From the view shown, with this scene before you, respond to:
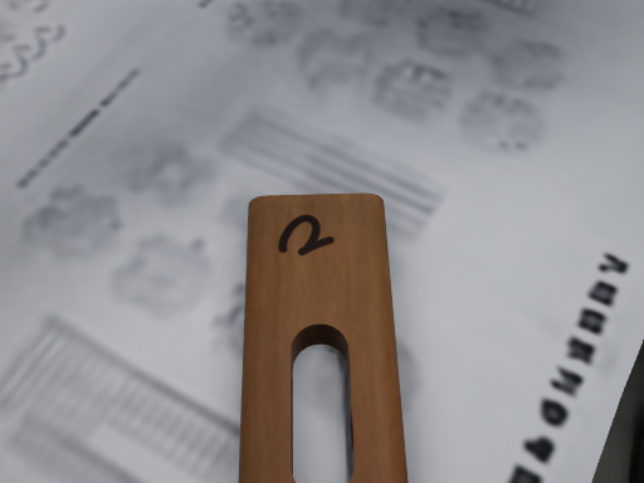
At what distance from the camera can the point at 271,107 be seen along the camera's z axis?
16.9 cm

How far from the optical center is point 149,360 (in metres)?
0.135

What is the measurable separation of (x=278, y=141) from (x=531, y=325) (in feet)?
0.232

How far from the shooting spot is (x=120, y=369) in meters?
0.134

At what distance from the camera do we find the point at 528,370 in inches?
5.17

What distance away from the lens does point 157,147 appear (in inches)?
6.41

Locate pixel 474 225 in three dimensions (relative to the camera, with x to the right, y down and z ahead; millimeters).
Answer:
(33, -3, 150)

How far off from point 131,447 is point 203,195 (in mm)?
57

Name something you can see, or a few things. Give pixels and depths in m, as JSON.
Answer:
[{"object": "wooden burr stick", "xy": [331, 302], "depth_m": 0.130}]

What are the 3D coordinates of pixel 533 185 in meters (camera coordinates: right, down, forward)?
(0.047, -0.013, 0.155)

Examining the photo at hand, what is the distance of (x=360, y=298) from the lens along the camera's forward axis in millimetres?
131

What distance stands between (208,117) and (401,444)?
91 millimetres

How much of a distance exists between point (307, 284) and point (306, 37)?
79mm

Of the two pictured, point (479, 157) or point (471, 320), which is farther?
point (479, 157)

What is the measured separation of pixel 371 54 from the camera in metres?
0.178

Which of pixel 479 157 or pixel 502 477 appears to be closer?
pixel 502 477

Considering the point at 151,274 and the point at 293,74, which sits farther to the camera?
the point at 293,74

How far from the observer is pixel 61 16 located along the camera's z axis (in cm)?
18.6
